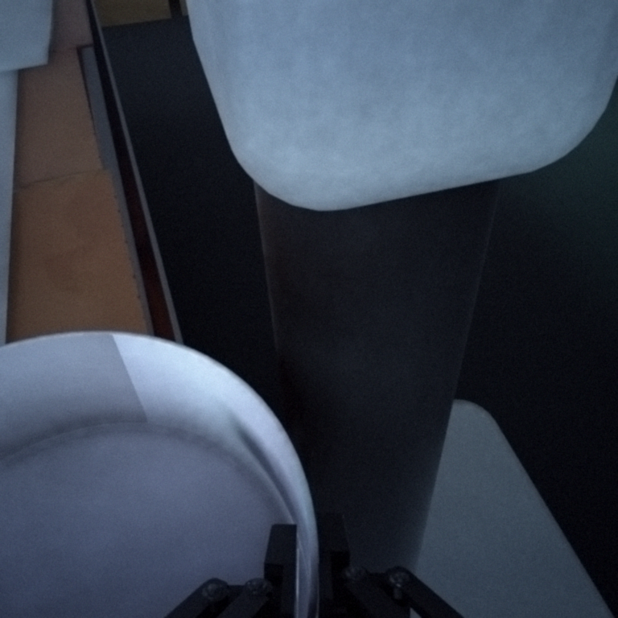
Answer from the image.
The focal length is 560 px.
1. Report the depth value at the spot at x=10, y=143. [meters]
Around 0.513 meters.
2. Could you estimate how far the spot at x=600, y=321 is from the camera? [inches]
Maybe 54.7 inches.
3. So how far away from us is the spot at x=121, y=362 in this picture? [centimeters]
20.0 centimeters.
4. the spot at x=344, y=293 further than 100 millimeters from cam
yes
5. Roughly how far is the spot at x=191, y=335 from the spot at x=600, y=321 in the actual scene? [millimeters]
It's about 1014 millimeters.
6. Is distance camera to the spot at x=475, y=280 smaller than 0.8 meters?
yes
